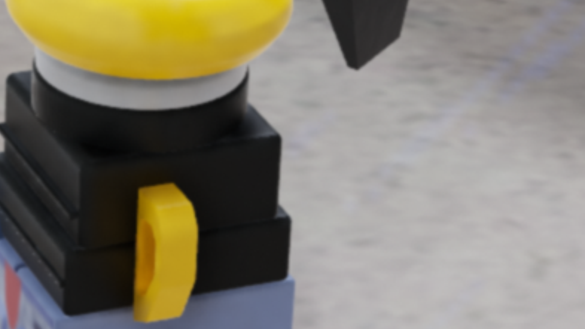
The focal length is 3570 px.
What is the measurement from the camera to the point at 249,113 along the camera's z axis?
51.4 centimetres

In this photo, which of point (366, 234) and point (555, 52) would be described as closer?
point (366, 234)

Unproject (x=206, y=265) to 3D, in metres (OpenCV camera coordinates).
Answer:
(-0.012, 0.015, 0.513)

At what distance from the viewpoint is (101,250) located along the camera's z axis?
50.4 cm

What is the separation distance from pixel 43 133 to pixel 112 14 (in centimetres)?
2.9

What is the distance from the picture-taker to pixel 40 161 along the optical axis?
51.3cm

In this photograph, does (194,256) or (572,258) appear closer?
(194,256)

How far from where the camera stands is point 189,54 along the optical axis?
1.606 feet

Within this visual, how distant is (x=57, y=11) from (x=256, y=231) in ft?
0.153

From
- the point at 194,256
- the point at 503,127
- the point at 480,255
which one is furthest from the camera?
the point at 503,127

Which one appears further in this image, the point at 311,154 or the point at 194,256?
the point at 311,154

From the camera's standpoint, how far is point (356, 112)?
61.8 centimetres

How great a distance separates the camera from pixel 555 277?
1.865ft

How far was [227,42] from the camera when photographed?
1.613 feet

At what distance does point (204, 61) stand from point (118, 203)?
1.01 inches

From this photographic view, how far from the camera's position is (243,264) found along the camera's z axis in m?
0.515

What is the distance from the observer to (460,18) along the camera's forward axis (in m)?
0.655

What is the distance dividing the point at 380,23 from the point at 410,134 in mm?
161

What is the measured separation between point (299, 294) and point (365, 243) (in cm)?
2.1

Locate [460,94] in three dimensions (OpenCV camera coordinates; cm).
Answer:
(3.0, -1.2, 62.6)

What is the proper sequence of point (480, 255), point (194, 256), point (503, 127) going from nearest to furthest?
point (194, 256), point (480, 255), point (503, 127)

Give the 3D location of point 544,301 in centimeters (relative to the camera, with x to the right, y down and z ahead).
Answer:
(4.0, 2.2, 56.1)

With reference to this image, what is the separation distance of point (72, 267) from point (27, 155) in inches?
0.85
